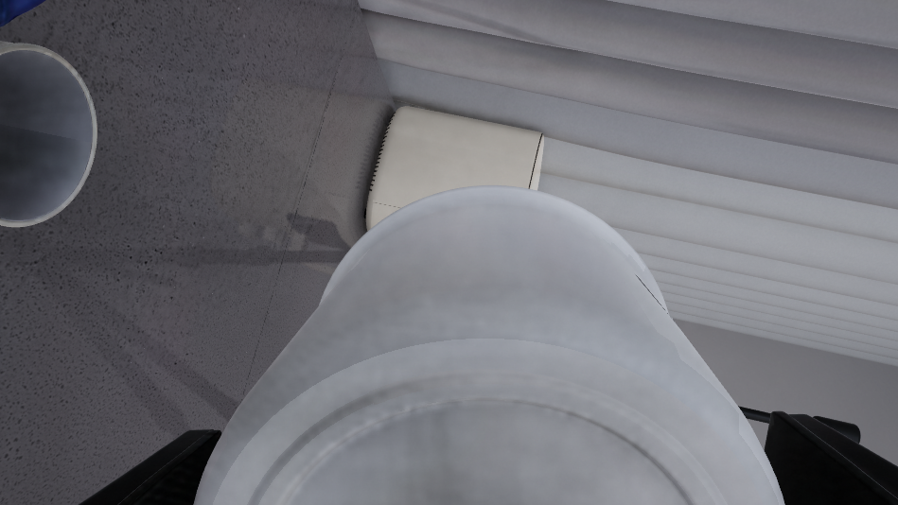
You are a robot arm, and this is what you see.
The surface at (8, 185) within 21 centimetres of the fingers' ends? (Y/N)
N

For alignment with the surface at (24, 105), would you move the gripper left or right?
left

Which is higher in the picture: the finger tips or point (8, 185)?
point (8, 185)

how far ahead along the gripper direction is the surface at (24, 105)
23.0 centimetres

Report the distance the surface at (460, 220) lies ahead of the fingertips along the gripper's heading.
2.4 centimetres

